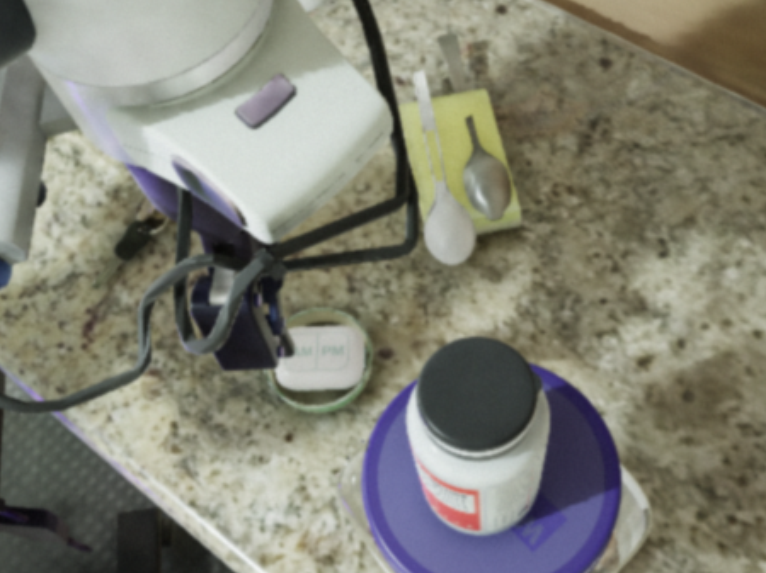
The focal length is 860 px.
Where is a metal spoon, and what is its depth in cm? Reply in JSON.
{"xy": [491, 177], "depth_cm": 60.4}
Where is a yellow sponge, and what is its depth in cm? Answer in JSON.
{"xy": [451, 114], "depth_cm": 64.5}
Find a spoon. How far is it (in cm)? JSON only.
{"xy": [446, 213], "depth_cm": 59.8}
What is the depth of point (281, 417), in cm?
58.1
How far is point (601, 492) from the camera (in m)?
0.37
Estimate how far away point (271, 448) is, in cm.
57.2
